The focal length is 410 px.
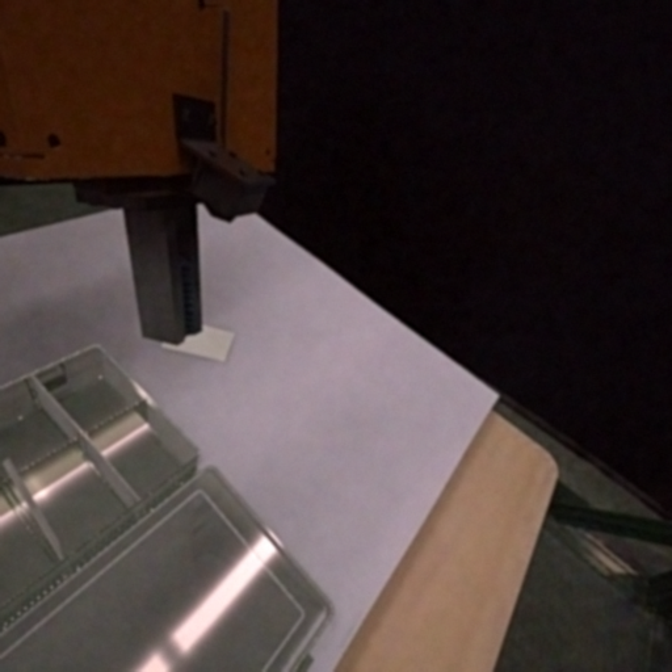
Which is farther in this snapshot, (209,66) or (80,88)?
(209,66)

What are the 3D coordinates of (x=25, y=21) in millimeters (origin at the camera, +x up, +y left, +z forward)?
(85, 84, 111)

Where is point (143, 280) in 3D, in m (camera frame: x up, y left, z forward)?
(0.028, 0.096, 0.206)

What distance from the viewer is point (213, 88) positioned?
18.7 cm

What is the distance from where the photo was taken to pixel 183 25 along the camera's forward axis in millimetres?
163

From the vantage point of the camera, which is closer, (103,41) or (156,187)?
(103,41)

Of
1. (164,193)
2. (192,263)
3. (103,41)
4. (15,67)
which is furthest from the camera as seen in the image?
(192,263)

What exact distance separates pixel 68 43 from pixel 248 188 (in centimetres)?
7.2

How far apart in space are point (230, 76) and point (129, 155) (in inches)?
3.08

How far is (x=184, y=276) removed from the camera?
0.711 feet

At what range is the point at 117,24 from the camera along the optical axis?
5.37 inches

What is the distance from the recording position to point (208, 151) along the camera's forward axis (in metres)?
0.177

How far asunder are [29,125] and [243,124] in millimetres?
117

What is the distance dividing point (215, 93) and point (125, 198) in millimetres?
67

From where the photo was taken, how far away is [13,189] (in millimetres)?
1428

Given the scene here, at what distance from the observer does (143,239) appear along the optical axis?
0.196 m

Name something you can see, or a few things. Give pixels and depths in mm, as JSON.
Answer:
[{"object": "divider", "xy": [25, 496], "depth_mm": 222}]

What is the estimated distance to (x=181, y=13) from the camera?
16.1 cm
